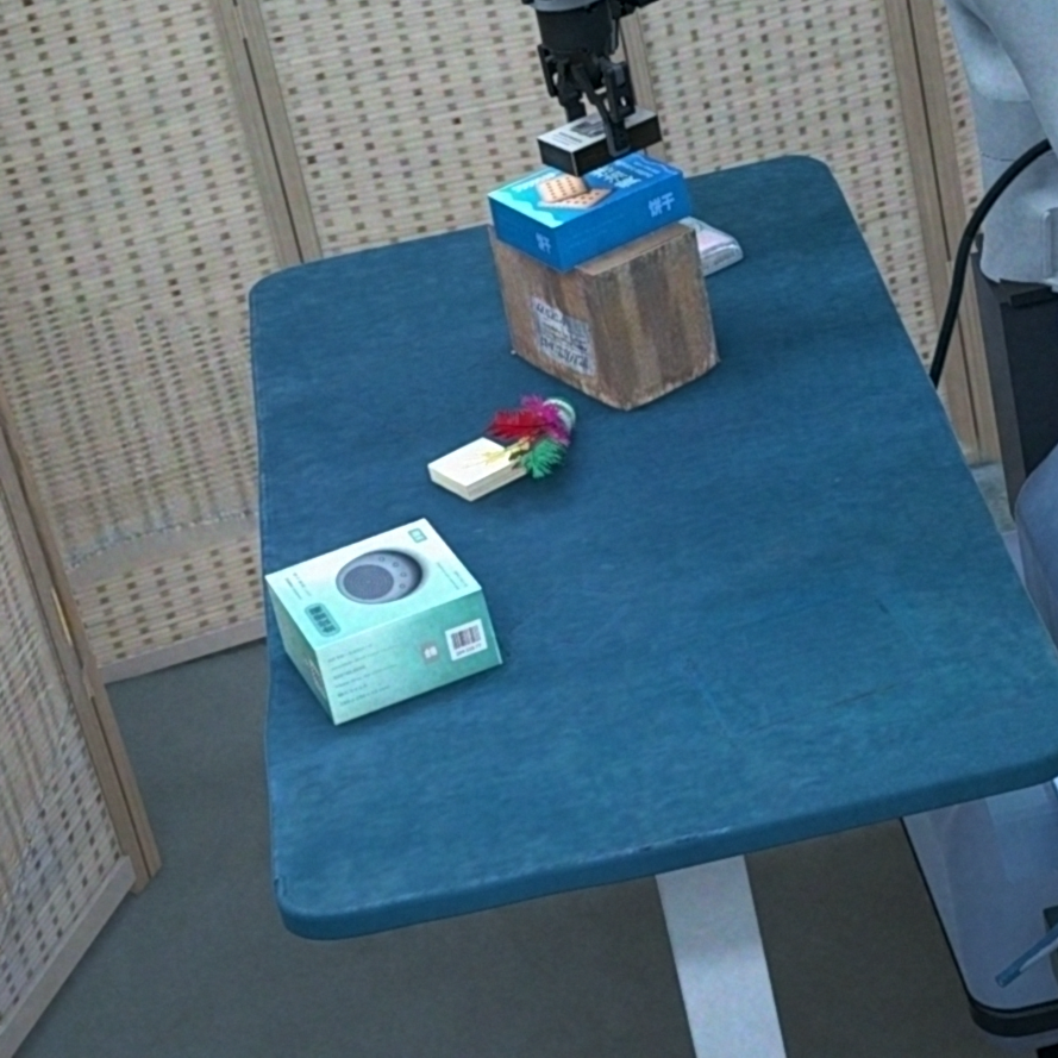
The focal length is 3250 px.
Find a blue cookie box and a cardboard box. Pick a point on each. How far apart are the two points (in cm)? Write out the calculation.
Blue cookie box: pixel (645, 196), depth ≈ 337.4 cm
Cardboard box: pixel (637, 313), depth ≈ 336.4 cm
Offset across the image ≈ 12.2 cm
Depth offset = 337.4 − 336.4 = 1.0 cm
Total distance = √(offset across the image² + depth offset²) = √(12.2² + 1.0²) = 12.2 cm
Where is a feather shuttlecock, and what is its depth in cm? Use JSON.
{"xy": [548, 421], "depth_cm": 333.1}
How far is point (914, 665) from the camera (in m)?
2.846
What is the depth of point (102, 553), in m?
4.512
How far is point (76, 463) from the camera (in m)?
4.445
